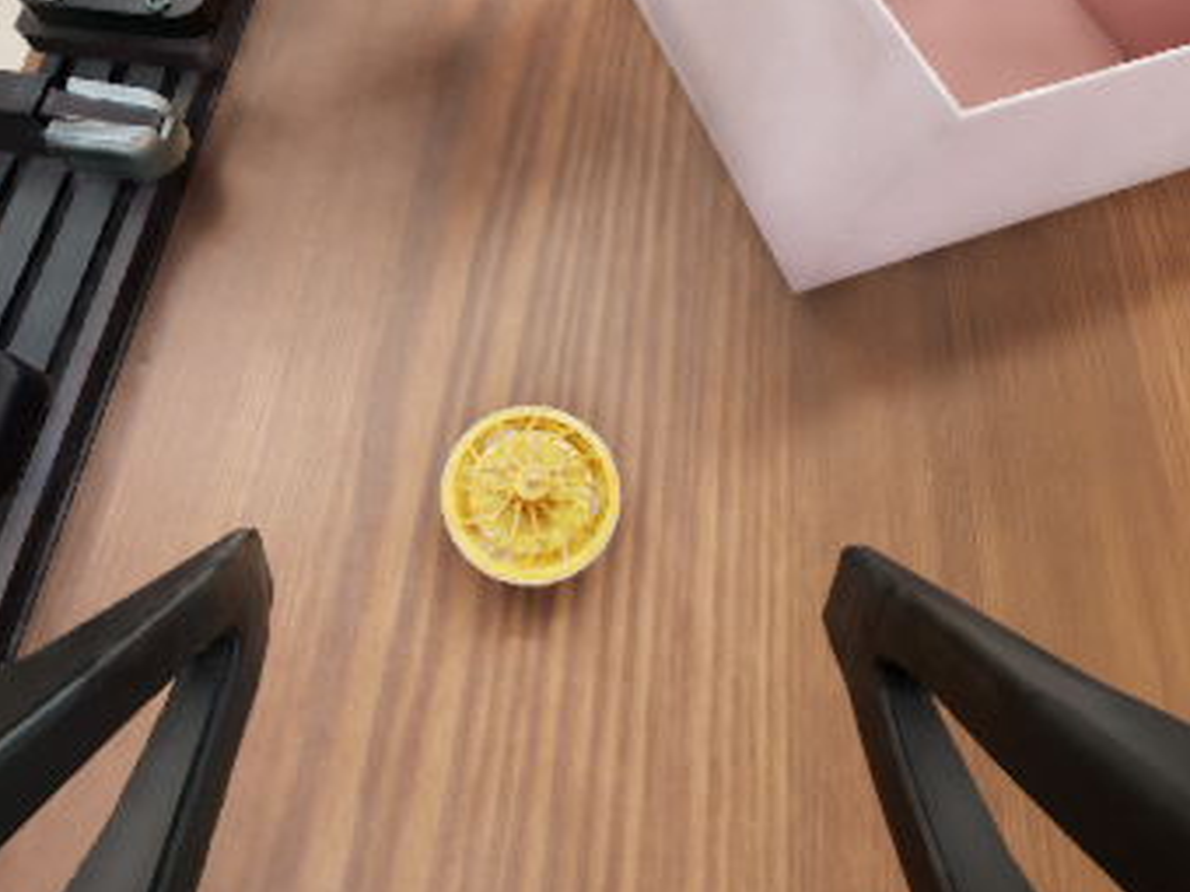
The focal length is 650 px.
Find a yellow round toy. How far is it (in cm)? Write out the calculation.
Position in the image: (498, 480)
Opposite edges: (441, 496), (618, 496)
Apparent span = 618 - 441 = 177 px
Real span ≈ 5.0 cm
Depth = focal length · real span / apparent span = 650 · 5.0 / 177 = 18.4 cm
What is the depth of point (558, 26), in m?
0.280
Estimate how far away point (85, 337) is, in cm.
21.1
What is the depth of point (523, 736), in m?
0.186
